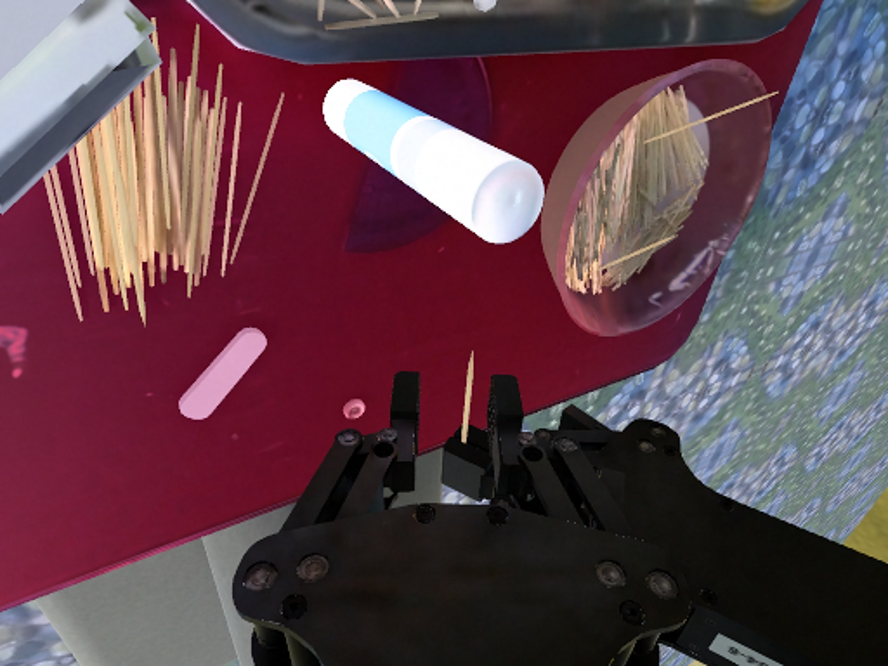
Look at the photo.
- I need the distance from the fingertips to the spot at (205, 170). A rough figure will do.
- Roughly 12 cm.
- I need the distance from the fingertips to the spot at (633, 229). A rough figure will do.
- Roughly 20 cm.
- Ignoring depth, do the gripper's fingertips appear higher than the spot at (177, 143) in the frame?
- No.
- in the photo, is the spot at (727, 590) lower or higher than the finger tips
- Lower.
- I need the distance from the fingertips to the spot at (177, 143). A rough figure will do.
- Roughly 12 cm.
